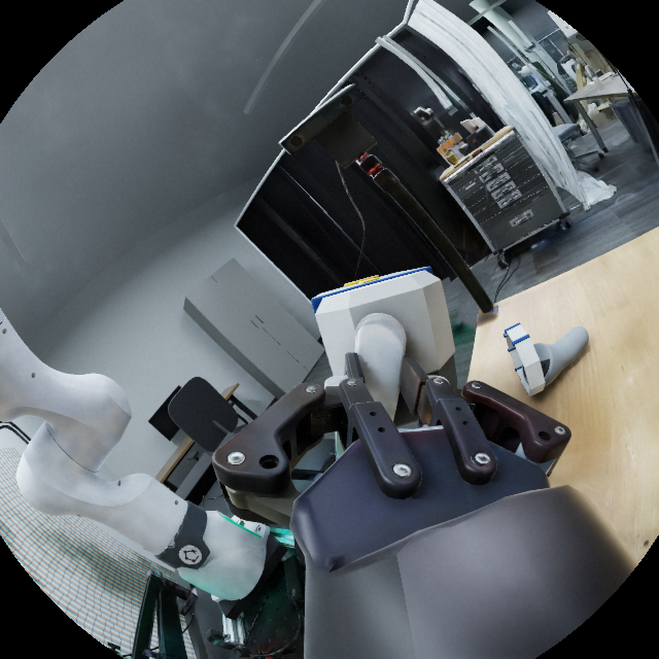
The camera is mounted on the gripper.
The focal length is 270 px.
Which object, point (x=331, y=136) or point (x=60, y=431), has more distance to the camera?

Point (x=331, y=136)

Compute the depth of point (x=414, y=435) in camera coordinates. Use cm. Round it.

9 centimeters

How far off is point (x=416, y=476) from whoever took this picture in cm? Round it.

6 centimeters

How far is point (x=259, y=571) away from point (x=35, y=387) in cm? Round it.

39 centimeters

